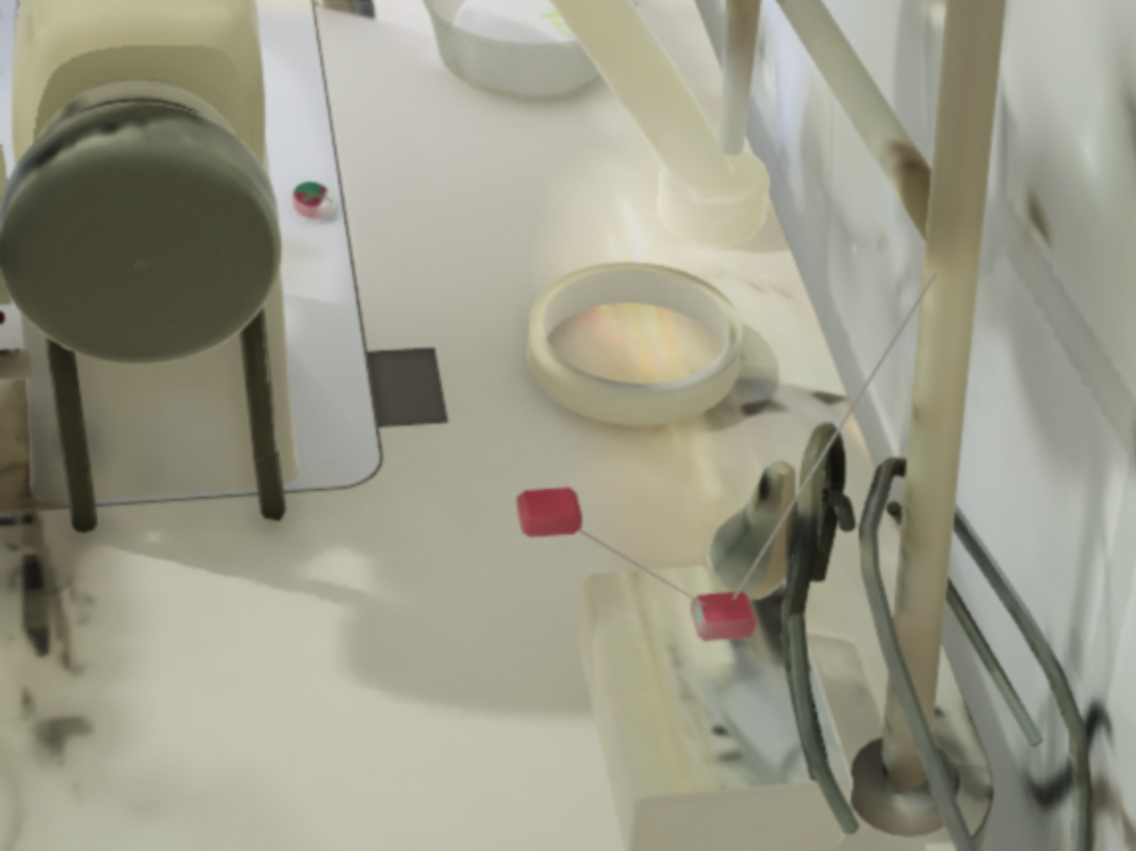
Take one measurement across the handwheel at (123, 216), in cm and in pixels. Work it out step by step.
Physical span ≈ 9.9 cm
Edges: (39, 132), (239, 332)
Span in pixels = √((239 − 39)² + (332 − 132)²) = 283 px
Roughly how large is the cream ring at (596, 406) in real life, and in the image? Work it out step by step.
Physical span ≈ 9.2 cm
Edges: (528, 343), (742, 343)
Span in pixels = 742 − 528 = 214 px
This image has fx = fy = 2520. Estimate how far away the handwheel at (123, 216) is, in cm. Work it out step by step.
Depth = focal length × physical span / span in pixels = 2520 × 9.9 / 283 = 88.2 cm
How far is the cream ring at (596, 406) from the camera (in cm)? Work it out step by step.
Depth = focal length × physical span / span in pixels = 2520 × 9.2 / 214 = 108.3 cm
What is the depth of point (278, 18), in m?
1.318
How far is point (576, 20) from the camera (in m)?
1.131
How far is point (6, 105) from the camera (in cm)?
123.9
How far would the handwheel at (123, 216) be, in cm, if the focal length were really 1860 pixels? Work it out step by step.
Depth = focal length × physical span / span in pixels = 1860 × 9.9 / 283 = 65.1 cm
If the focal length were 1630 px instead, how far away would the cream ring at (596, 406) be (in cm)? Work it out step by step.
Depth = focal length × physical span / span in pixels = 1630 × 9.2 / 214 = 70.1 cm
